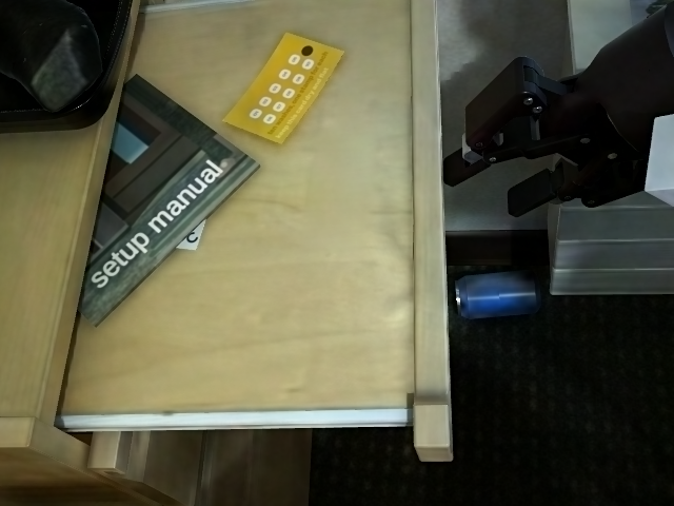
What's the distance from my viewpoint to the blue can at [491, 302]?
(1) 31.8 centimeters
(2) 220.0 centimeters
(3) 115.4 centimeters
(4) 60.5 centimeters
(3) 115.4 centimeters
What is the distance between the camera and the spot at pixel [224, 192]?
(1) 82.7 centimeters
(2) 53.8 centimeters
(2) 53.8 centimeters
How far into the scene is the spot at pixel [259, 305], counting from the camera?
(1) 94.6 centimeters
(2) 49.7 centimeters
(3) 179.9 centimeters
(2) 49.7 centimeters
